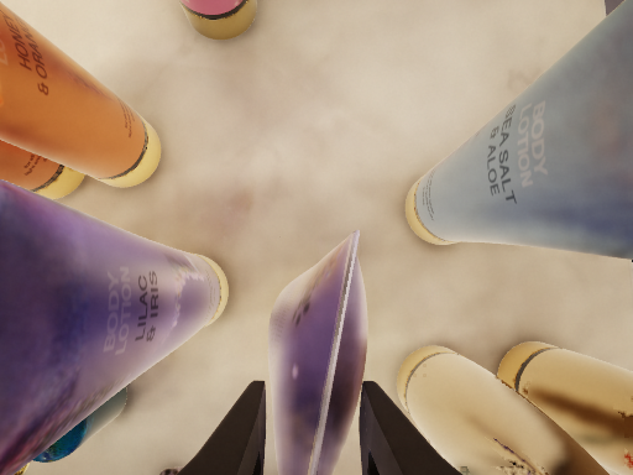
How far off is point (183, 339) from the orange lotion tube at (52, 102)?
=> Best guess: 0.112 m.
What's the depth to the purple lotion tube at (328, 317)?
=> It's about 0.104 m away.
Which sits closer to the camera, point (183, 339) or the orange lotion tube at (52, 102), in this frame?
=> That would be the orange lotion tube at (52, 102).
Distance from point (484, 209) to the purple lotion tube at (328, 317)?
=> roughly 0.109 m
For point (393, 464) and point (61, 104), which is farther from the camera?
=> The more distant is point (61, 104).
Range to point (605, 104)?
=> Approximately 0.123 m.
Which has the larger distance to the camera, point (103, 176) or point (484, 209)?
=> Point (103, 176), it's more distant.
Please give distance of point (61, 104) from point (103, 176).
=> Straight line: 0.079 m.
